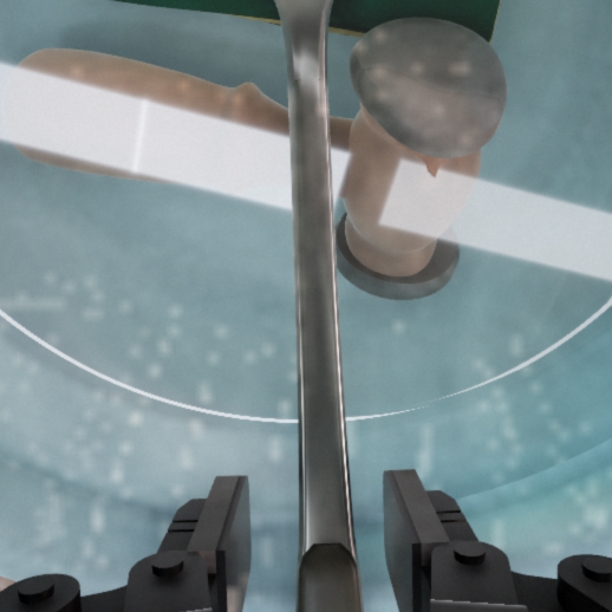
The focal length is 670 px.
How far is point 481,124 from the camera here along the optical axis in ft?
0.460

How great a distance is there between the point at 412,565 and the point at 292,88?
96mm

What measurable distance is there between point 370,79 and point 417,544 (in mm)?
90

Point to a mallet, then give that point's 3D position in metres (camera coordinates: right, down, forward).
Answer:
[399, 112], at (0.019, -0.040, 0.137)

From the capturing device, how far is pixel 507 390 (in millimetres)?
182

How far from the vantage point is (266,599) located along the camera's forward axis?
0.523 ft

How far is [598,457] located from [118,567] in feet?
0.374

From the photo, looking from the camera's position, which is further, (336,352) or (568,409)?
(568,409)

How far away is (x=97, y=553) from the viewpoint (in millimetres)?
157

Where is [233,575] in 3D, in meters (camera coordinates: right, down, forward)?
(-0.013, 0.049, 0.124)

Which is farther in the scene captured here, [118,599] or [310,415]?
[310,415]

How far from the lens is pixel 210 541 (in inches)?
4.66

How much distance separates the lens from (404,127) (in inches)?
5.44

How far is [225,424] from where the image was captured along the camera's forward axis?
0.189 m

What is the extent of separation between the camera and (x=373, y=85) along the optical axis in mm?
137

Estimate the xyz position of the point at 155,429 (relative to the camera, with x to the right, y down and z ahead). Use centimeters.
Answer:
(-4.0, 3.3, 18.1)

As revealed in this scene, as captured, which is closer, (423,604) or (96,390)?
(423,604)

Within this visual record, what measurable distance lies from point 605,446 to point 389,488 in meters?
0.054
